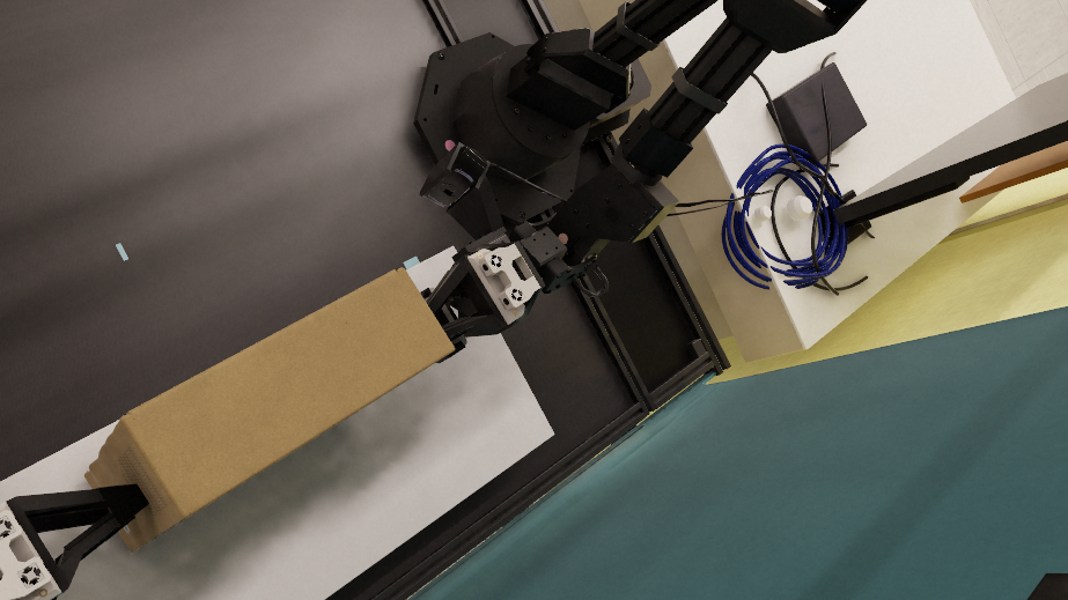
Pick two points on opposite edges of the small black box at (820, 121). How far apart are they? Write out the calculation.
Physical size ≈ 11.0 cm
Endpoints: (800, 82), (835, 149)
Apparent size = √((835 − 800)² + (149 − 82)²) = 76 px
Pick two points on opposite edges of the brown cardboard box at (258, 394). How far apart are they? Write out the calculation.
Physical size ≈ 7.0 cm
Endpoints: (233, 355), (294, 451)
Apparent size = √((294 − 233)² + (451 − 355)²) = 114 px
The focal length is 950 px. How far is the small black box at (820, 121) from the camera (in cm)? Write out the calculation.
Depth = focal length × physical size ÷ apparent size = 950 × 11.0 ÷ 76 = 137.5 cm
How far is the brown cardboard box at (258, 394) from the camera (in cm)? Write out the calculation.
Depth = focal length × physical size ÷ apparent size = 950 × 7.0 ÷ 114 = 58.3 cm
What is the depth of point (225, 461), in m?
0.562
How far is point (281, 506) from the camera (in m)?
0.791
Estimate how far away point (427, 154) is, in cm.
101.0
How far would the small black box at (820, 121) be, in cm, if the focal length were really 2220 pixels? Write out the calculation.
Depth = focal length × physical size ÷ apparent size = 2220 × 11.0 ÷ 76 = 321.3 cm
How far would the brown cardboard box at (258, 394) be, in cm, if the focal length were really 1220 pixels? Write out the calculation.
Depth = focal length × physical size ÷ apparent size = 1220 × 7.0 ÷ 114 = 74.9 cm
